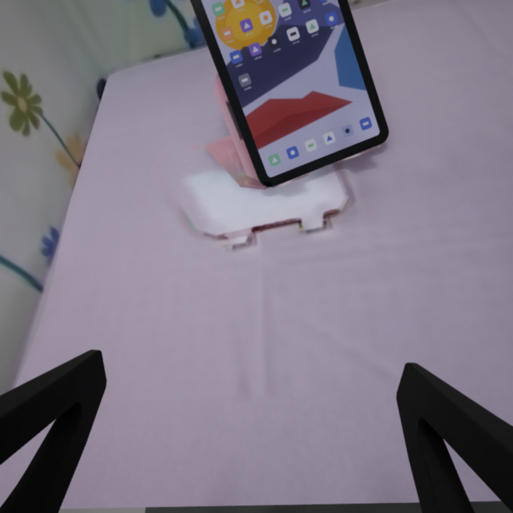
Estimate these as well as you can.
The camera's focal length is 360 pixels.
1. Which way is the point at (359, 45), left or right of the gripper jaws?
right
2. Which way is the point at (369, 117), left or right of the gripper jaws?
right
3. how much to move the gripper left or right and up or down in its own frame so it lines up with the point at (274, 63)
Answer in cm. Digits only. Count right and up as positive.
(0.5, 9.4)
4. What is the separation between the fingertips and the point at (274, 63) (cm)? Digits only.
32.4
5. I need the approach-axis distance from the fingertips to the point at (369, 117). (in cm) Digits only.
30.3
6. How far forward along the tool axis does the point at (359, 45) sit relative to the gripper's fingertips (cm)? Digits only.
32.2
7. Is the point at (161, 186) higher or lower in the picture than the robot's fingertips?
higher
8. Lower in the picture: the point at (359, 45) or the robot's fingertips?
the robot's fingertips
